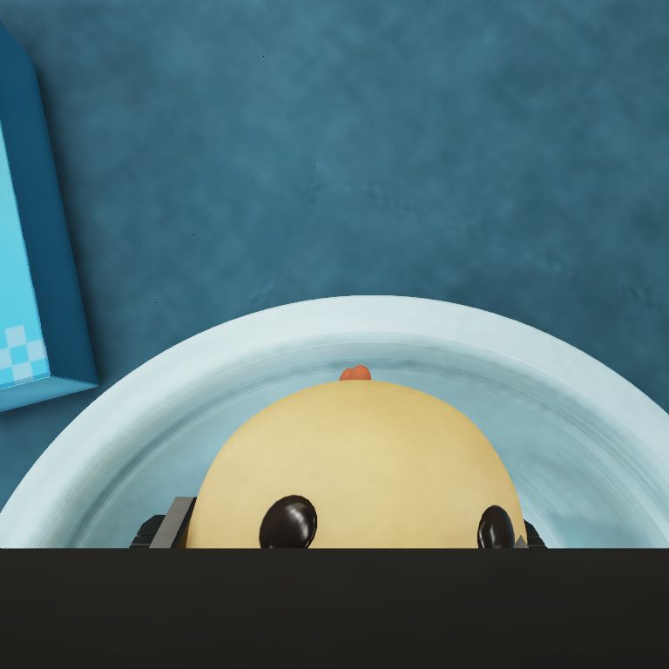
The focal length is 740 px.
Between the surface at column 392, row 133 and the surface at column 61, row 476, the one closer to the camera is the surface at column 61, row 476.
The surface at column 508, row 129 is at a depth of 13.1 inches.
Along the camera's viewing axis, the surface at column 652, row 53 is 13.3 inches out.
